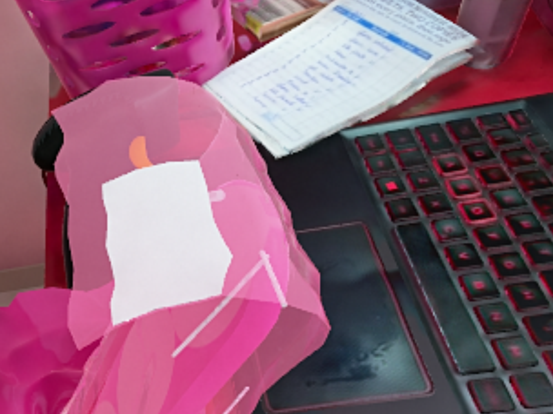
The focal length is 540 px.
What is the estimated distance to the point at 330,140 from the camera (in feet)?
1.240

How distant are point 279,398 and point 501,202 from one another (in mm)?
173

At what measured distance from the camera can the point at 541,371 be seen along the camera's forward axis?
279 millimetres

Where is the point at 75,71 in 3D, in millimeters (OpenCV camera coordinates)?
(-148, -99, 380)

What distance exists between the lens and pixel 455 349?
283 mm

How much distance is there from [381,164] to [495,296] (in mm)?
104

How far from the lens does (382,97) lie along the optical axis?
0.393m

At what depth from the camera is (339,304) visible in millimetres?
297

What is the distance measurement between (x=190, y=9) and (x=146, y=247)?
32.1 cm

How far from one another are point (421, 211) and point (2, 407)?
9.92 inches

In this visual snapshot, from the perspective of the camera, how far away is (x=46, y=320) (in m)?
0.179

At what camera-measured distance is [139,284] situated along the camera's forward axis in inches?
3.10

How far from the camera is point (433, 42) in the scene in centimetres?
40.7

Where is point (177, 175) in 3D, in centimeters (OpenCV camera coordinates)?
(-1.9, -0.6, 9.8)
